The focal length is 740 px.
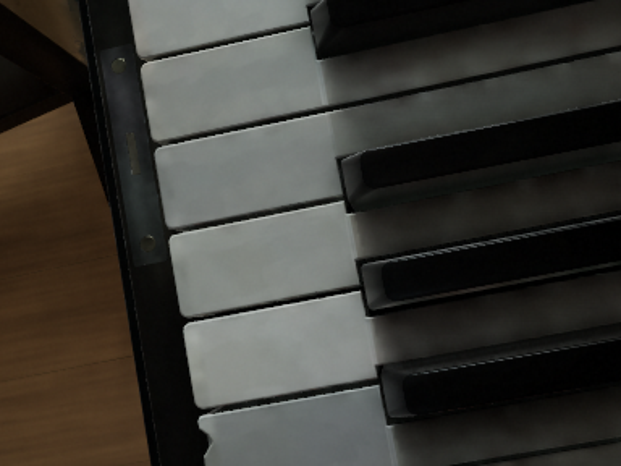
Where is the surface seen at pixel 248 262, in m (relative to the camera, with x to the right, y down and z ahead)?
(-0.016, 0.008, 0.193)

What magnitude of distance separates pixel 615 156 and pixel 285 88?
8.8 cm

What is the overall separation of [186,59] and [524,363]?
117 mm

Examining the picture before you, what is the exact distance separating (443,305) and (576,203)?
0.138ft

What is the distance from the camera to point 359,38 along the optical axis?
0.191 metres

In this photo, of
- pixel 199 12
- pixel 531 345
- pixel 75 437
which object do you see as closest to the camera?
pixel 531 345

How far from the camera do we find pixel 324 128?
7.63 inches

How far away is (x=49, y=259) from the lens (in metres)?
1.020

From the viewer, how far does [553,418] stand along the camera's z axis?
18.0cm

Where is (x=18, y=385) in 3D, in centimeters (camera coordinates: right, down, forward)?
(-39.7, 20.8, 101.4)

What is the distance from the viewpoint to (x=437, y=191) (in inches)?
7.72

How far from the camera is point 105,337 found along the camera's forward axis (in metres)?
0.997

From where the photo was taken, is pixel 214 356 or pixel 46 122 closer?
pixel 214 356

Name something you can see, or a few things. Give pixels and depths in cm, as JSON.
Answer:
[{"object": "white key", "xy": [259, 368], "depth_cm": 19.1}]

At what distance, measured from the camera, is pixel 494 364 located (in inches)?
6.75

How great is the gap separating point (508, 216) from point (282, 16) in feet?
0.261

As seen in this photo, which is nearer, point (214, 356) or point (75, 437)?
point (214, 356)

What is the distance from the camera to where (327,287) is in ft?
0.624
